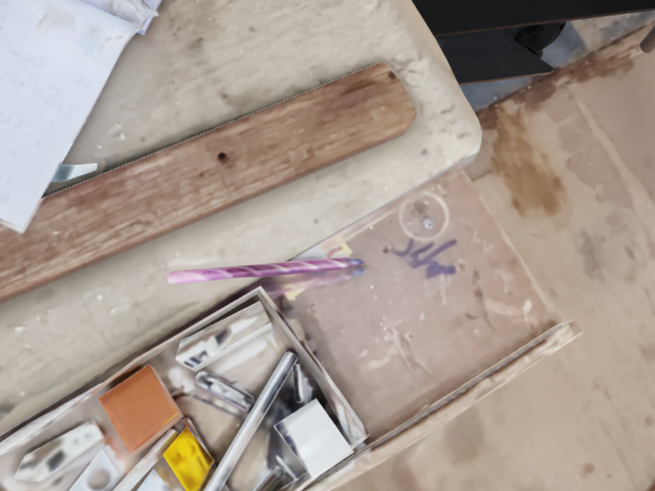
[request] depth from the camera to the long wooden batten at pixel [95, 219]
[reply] 66.3 cm
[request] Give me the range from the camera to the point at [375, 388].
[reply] 67.2 cm
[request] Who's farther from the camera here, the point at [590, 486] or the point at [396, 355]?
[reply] The point at [590, 486]
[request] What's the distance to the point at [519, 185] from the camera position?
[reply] 153.7 cm
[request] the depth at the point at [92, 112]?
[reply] 69.2 cm
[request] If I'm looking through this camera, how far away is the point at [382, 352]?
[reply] 67.7 cm
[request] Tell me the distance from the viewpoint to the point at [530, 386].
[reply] 147.9 cm
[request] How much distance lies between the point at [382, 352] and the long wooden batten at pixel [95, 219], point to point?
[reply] 19.6 cm
